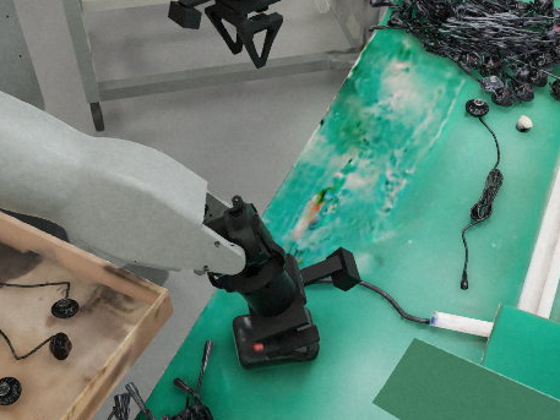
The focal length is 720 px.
I want to know how far the spot at <324, 282> is from the camera. Answer in centimetres. Roughly is fine.
=> about 99 cm
how far behind the spot at <55, 186>, depth-wise, is the spot at <86, 271>? Answer in centimetres. Roughly is fine.
=> about 46 cm
Tell me which of the spot at <416, 16> and the spot at <246, 331> sits nearer to the lens.
=> the spot at <246, 331>
Find how much deeper the spot at <520, 27> is than the spot at <507, 326> in this image. Answer in centimetres. Roughly is fine.
=> about 40 cm
How distant is the spot at <416, 16> from the spot at <86, 271>? Answer in centimetres. Roughly is fine.
=> about 78 cm
